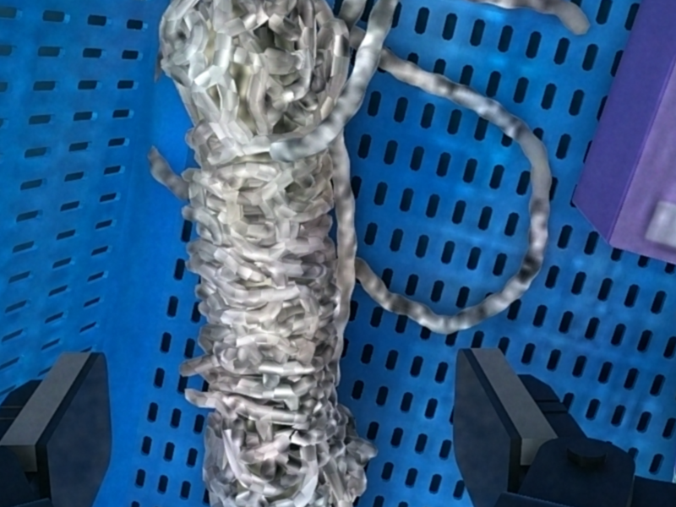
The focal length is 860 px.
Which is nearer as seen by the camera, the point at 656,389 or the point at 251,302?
the point at 251,302

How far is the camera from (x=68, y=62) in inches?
7.66

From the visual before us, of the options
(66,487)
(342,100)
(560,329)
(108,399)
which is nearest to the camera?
(66,487)

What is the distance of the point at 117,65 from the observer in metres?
0.214

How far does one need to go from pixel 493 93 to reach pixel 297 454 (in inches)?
4.38

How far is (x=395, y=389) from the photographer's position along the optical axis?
0.844ft

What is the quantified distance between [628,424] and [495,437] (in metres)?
0.143

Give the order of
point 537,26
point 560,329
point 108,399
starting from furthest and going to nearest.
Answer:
point 560,329 → point 537,26 → point 108,399

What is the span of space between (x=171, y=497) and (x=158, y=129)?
0.117 meters

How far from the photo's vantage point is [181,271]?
0.257 metres

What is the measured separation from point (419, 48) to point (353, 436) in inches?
4.30

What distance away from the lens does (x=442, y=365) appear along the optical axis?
0.846 ft

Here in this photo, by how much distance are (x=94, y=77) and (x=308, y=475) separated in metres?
0.116

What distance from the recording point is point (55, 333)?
22.3 centimetres

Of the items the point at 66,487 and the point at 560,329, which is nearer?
the point at 66,487

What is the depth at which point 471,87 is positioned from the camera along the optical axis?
0.232m

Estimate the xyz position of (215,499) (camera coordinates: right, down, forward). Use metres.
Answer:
(-0.037, 0.074, 0.259)

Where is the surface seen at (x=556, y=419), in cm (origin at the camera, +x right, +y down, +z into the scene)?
(3.3, 2.5, 13.4)

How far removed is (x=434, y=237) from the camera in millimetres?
244

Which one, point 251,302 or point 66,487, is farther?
point 251,302

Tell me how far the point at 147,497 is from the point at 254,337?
3.51 inches

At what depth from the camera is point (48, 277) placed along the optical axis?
0.698ft

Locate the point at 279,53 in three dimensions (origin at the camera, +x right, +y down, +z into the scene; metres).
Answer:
(-0.014, -0.046, 0.199)
